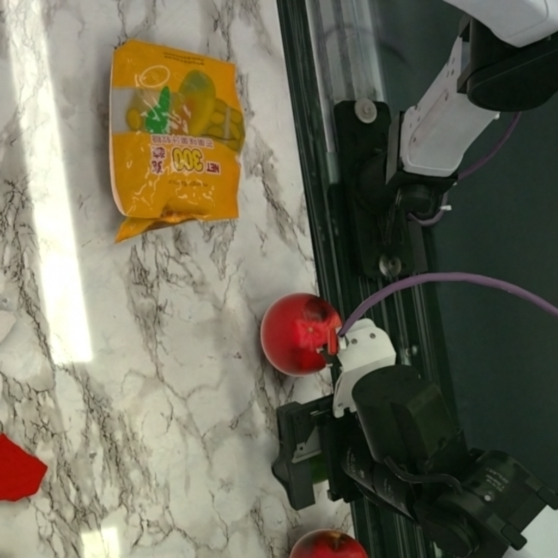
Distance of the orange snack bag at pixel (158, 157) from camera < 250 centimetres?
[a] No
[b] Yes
b
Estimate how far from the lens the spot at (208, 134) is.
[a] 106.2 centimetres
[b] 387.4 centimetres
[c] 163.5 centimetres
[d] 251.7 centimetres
a
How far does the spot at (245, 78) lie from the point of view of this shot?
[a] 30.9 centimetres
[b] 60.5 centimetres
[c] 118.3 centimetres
c
